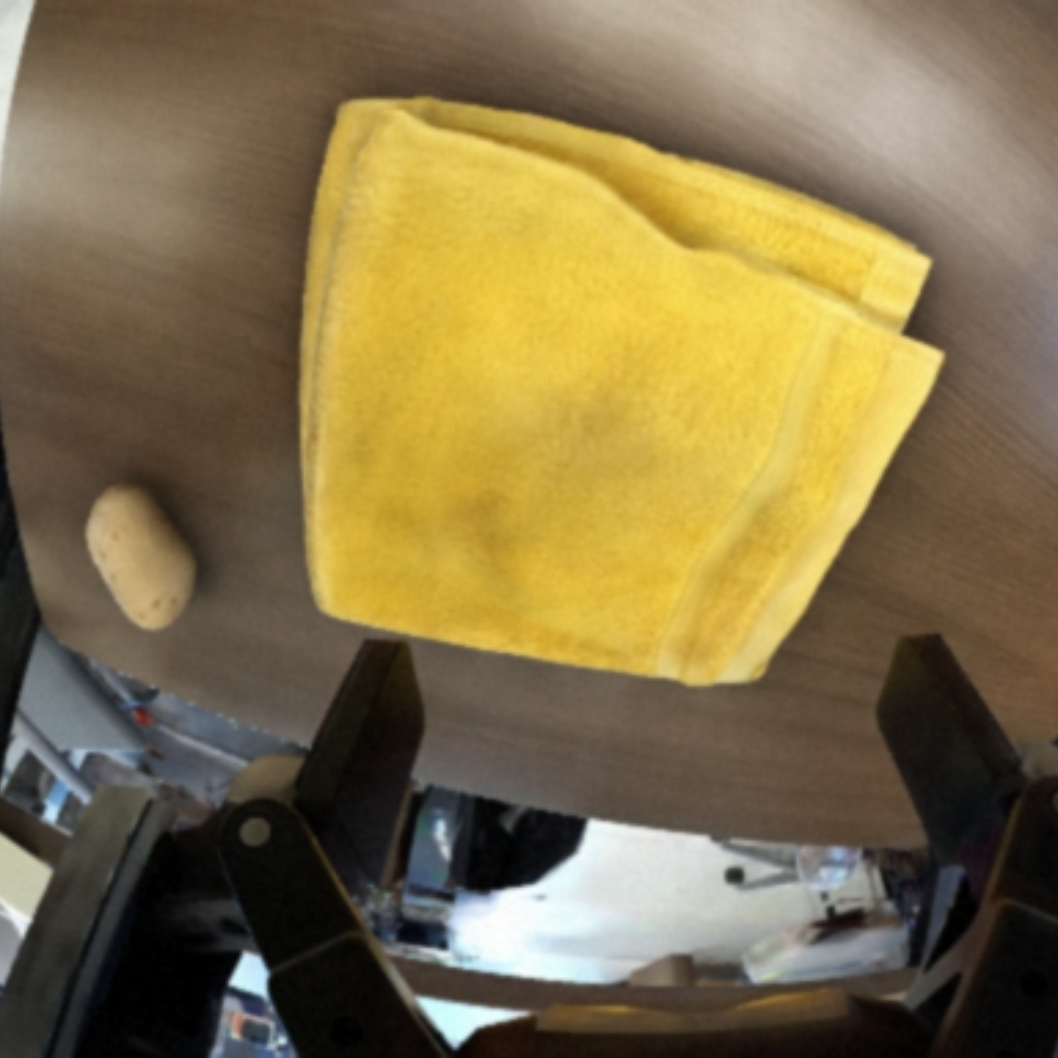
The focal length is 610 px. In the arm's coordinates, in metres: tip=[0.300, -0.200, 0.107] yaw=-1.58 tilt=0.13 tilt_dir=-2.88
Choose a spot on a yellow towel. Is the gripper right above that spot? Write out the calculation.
Yellow towel: at (593, 447)
Spot straight below the gripper: (631, 462)
Gap right in the image: about -0.011 m
Gap up in the image: about 0.004 m
Image right, in the arm's axes = (cos(yaw), sin(yaw)) = (cos(-1.58), sin(-1.58)) = (-0.009, -1.000)
Image up, in the arm's axes = (-sin(yaw), cos(yaw)) = (1.000, -0.009)
Move = gap right * image right + gap up * image up = -0.011 * (-0.009, -1.000) + 0.004 * (1.000, -0.009) = (0.004, 0.011) m
New position = tip + move = (0.300, -0.200) + (0.004, 0.011) = (0.304, -0.189) m
Length of the move = sqrt(0.004^2 + 0.011^2) = 0.012 m
Lined up (within 0.02 m)? 0.012 < 0.02, so yes
